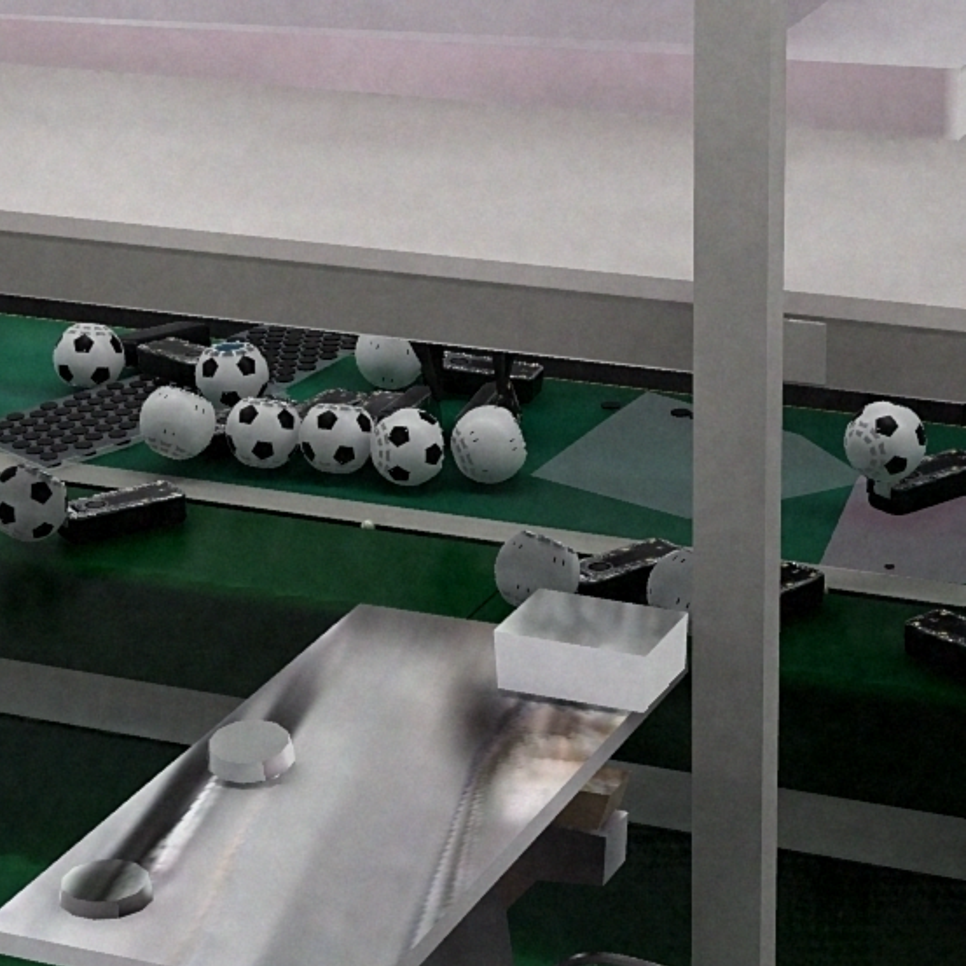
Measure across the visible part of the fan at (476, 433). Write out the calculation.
Actual size ≈ 5.8 cm
Edge pixels: (451, 437), (518, 429)
Size in pixels = √((518 - 451)² + (437 - 429)²) = 67 px
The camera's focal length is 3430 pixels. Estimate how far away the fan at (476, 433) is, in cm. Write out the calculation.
Depth = focal length × actual size / size in pixels = 3430 × 5.8 / 67 = 296.9 cm
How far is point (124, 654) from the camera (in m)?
2.624
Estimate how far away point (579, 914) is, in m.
2.202
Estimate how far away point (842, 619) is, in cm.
263.4
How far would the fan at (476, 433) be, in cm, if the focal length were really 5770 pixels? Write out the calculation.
Depth = focal length × actual size / size in pixels = 5770 × 5.8 / 67 = 499.5 cm
